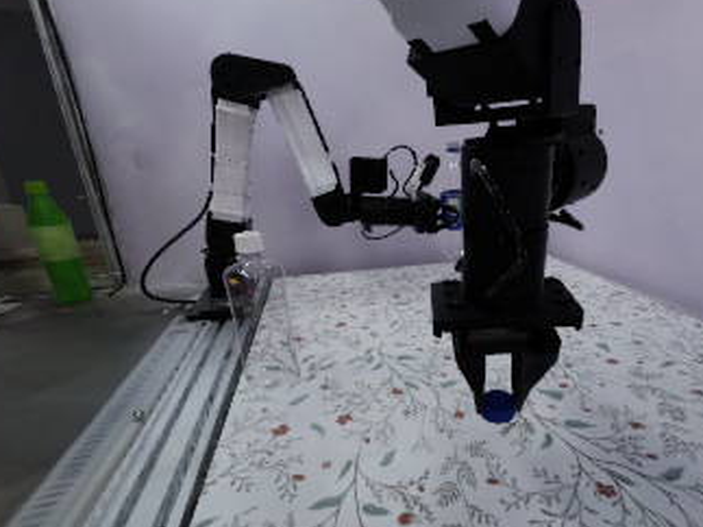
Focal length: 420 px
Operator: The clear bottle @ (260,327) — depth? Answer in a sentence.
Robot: The range from the camera to the clear bottle @ (260,327) is 0.515m.
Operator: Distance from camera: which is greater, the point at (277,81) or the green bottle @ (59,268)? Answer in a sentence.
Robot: In terms of distance to the camera, between the point at (277,81) and the green bottle @ (59,268) the larger belongs to the green bottle @ (59,268).
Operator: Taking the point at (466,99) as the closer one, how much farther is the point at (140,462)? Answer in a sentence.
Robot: Along the optical axis, the point at (140,462) is offset behind the point at (466,99) by 0.184m.
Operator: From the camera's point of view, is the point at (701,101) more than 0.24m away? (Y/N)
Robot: Y.
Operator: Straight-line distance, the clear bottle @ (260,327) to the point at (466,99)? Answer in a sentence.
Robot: The actual distance between the clear bottle @ (260,327) and the point at (466,99) is close to 0.358m.
